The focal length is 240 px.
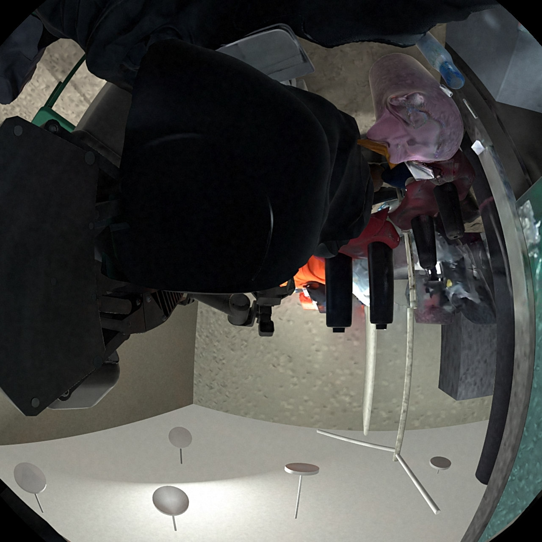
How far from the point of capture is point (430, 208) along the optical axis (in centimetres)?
40.5

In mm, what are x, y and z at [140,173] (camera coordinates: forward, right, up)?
(95, -60, 45)

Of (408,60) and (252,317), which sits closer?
(408,60)

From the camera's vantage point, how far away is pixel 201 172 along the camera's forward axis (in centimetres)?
10.6

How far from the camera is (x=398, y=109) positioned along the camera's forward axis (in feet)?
0.648

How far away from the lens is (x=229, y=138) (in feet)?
0.349

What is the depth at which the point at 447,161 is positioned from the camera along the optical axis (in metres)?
0.255

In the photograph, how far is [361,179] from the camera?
0.988 ft

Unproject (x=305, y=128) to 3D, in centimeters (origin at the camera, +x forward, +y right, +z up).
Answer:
(13.0, 2.1, 8.7)

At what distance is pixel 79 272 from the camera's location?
0.201 ft

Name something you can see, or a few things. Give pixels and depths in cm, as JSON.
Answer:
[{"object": "blue bottle", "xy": [446, 66], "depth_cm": 14.6}, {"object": "thread cone", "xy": [343, 292], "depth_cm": 62.8}]

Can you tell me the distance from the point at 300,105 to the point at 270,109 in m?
0.033

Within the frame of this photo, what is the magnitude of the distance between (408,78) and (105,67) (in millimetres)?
411

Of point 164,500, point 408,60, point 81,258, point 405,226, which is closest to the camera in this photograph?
point 81,258

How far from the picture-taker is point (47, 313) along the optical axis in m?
0.047

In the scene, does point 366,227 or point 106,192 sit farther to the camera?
point 366,227

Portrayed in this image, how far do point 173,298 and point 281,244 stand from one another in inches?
3.16

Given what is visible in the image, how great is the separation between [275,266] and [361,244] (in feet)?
1.629
